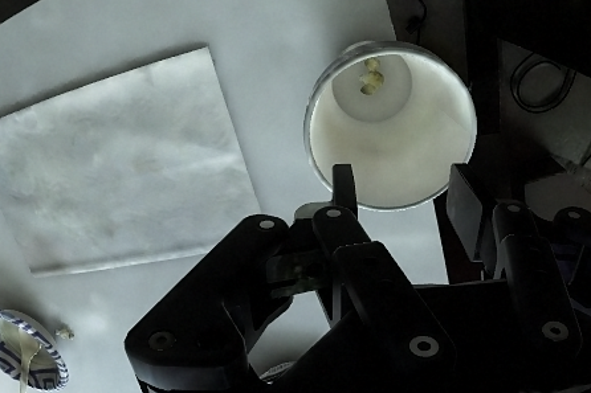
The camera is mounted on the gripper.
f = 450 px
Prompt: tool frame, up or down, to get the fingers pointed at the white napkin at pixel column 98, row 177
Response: It's down.

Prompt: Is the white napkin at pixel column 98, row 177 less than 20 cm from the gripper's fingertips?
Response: No

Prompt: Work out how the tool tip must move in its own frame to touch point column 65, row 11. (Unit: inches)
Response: The gripper should go 10 in to the left, 3 in up and 7 in forward.

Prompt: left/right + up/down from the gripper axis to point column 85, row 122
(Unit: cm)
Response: The in-plane displacement from the gripper axis to point column 85, row 122 amounts to 24 cm to the left and 3 cm down.

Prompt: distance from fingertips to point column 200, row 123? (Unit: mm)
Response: That's about 229 mm.

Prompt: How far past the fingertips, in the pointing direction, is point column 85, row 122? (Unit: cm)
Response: Looks like 19 cm.

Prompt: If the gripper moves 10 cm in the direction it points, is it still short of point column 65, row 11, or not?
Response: Yes

